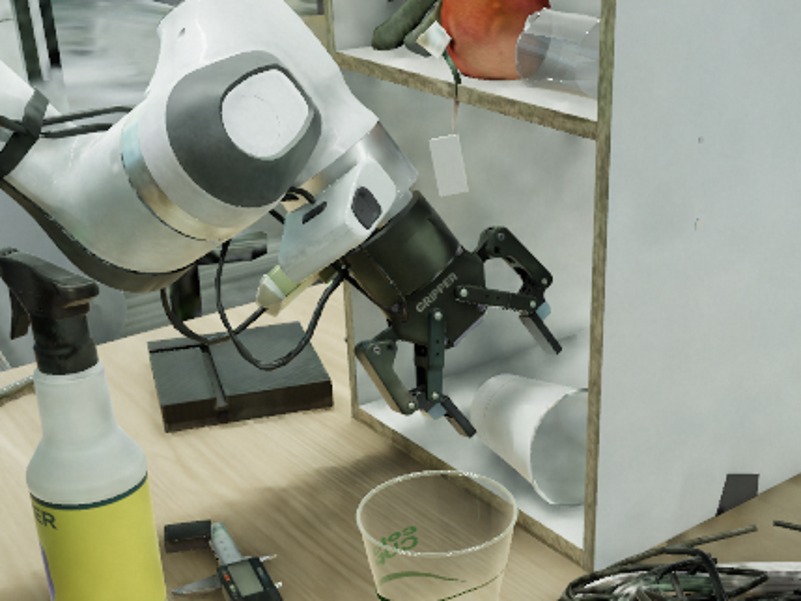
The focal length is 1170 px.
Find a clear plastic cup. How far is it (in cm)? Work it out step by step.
Position in the image: (458, 545)
Edges: (377, 594), (507, 558)
Size in the image = √((507 − 377)² + (594 − 558)²) = 135 px
Actual size ≈ 8.0 cm
Distance = focal length × actual size ÷ size in the image = 1170 × 8.0 ÷ 135 = 69.3 cm
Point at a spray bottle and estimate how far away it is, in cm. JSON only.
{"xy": [88, 478], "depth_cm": 67.7}
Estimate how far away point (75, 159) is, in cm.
73.8
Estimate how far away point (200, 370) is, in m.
1.058
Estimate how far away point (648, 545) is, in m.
0.847
